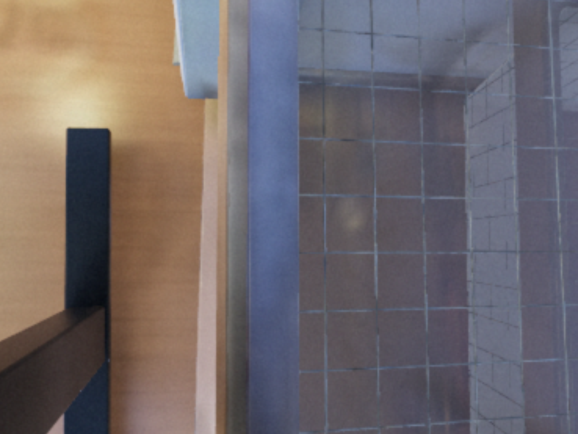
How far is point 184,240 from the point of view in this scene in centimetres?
76.0

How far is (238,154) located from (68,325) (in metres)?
0.478

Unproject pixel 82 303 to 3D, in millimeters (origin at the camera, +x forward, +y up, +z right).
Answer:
(652, -121, -291)

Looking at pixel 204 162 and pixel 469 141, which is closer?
pixel 469 141

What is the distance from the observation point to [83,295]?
0.653 m

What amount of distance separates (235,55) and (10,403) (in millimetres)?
334

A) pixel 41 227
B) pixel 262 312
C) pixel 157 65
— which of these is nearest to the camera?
pixel 262 312

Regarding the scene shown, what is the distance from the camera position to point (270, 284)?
0.312ft

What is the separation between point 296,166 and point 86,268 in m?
0.633

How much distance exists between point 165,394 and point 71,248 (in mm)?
275

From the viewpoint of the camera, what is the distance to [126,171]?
749mm

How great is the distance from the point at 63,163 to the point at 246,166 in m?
0.729

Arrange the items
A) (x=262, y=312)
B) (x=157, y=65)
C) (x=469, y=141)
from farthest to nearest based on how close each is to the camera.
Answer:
(x=157, y=65) → (x=469, y=141) → (x=262, y=312)

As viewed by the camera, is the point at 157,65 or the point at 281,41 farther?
the point at 157,65

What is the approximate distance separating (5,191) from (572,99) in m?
0.745

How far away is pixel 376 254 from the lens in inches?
11.44

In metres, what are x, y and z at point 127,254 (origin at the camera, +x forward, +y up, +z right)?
(0.743, -0.060, -0.259)

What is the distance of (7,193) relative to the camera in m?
0.714

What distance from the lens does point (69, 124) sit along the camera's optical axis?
73.7 centimetres

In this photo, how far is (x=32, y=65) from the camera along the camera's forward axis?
73.2cm

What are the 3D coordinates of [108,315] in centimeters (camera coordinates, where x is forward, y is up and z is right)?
(66.1, -14.0, -25.6)

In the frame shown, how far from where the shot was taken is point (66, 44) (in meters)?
0.743
